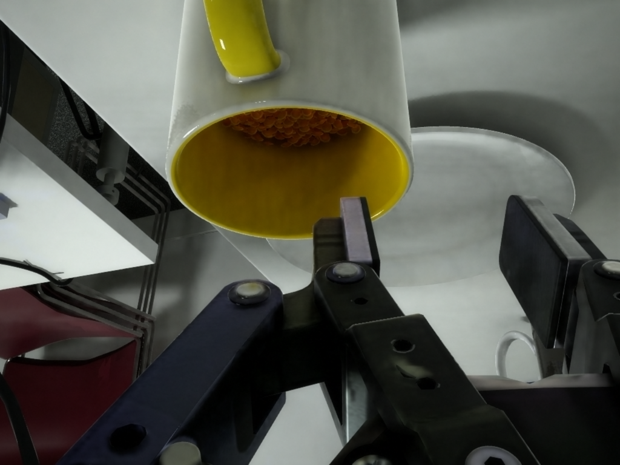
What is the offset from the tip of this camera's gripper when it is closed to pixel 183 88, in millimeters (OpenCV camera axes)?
(-73, -44, 34)

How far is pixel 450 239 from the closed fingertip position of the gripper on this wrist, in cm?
28.5

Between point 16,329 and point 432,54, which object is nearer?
point 432,54

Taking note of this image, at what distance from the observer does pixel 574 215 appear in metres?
0.428

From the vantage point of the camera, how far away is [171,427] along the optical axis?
0.281ft

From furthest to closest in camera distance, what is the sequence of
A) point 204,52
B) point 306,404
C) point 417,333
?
point 306,404, point 204,52, point 417,333

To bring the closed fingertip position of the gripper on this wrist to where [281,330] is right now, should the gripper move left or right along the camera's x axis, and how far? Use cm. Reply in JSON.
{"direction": "left", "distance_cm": 3.8}

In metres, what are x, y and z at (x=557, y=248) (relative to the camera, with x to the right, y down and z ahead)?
(0.052, 0.003, 0.133)

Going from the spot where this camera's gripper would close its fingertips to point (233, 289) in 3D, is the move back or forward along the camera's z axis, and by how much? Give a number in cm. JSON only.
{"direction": "back", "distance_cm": 5.1}

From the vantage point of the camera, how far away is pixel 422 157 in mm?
359

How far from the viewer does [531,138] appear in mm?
353

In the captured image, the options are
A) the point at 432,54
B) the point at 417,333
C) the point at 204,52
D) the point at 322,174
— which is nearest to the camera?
the point at 417,333

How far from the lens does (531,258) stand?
5.72 inches

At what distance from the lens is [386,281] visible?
1.555 ft

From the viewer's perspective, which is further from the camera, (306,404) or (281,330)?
(306,404)

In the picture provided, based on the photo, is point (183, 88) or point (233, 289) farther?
point (183, 88)

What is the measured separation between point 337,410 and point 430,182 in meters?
0.280

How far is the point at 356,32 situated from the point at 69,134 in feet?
5.729

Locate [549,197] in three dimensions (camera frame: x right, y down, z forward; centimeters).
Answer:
(14.3, -2.1, 38.1)

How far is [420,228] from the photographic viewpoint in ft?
1.417

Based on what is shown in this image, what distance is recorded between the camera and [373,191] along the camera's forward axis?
237mm

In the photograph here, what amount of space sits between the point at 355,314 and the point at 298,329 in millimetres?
13

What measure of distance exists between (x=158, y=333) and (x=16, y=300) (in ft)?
1.725

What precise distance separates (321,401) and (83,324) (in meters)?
0.677

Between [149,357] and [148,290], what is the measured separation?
0.674 feet

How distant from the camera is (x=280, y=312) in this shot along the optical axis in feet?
0.377

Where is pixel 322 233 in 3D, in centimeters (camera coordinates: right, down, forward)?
(0.3, 0.0, 15.0)
